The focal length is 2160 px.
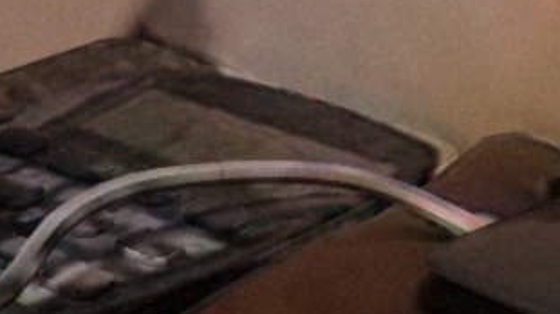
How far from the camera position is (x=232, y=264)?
0.540 metres

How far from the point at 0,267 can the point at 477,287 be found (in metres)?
0.121

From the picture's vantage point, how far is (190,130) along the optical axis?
2.035ft

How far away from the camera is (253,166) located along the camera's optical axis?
0.520 meters

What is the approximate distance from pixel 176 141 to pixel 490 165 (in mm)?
94

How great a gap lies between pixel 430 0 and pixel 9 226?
0.155 meters

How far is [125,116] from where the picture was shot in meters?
0.626

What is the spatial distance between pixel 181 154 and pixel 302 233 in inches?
2.24

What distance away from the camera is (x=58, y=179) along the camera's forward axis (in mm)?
579

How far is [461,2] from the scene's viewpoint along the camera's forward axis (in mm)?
621

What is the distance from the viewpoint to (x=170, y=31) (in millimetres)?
756

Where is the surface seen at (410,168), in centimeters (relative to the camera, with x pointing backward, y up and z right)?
(-60.8, -0.3, 3.7)

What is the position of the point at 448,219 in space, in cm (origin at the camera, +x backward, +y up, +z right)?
(-51.9, -1.5, 4.1)

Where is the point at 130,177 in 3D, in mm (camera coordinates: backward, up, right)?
(-501, -5, -35)

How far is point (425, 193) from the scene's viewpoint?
0.523 meters

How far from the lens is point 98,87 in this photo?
2.121 ft
